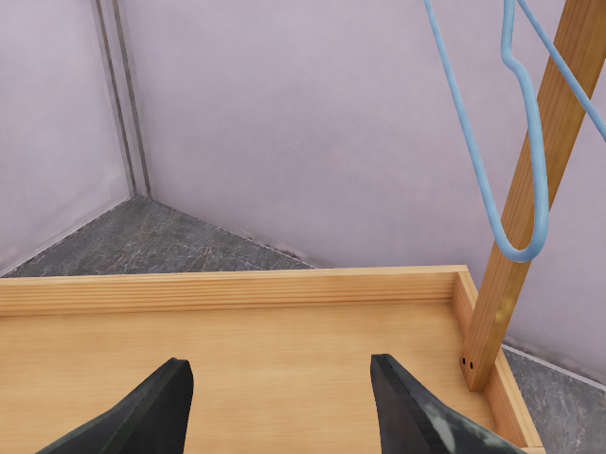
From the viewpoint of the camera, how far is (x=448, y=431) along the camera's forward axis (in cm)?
9.1

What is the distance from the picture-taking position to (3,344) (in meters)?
0.589

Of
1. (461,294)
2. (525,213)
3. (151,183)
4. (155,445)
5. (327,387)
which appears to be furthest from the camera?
(151,183)

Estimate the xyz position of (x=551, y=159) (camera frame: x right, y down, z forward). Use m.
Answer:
(0.162, -0.044, 0.370)

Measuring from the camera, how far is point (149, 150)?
2.788 ft

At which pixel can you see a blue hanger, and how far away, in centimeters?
(507, 32), 19.6 centimeters

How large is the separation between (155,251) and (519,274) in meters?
0.458

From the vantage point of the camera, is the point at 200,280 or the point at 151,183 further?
the point at 151,183

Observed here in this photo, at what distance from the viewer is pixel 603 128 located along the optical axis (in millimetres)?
243

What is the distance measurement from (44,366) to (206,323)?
16.5cm

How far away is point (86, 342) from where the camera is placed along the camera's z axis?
592 mm

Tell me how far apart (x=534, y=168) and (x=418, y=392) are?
0.082 metres

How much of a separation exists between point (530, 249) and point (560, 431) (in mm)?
436

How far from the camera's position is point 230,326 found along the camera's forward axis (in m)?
0.610

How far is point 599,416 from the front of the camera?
1.749 ft

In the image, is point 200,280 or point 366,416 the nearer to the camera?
point 366,416

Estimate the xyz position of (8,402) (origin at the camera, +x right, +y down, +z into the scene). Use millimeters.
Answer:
(-276, 164, 533)

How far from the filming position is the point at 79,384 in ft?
1.802
